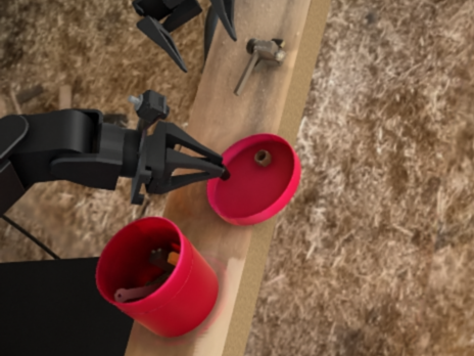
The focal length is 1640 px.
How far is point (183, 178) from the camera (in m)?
1.928
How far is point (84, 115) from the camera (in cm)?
189.2
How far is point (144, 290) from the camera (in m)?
1.862
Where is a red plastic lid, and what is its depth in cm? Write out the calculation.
Position in the image: (256, 191)
Opposite edges: (218, 214), (289, 144)
Span in pixels = √((289 - 218)² + (214 - 144)²) = 100 px
Actual span ≈ 11.9 cm
Depth = focal length · actual span / span in pixels = 1640 · 11.9 / 100 = 195.2 cm
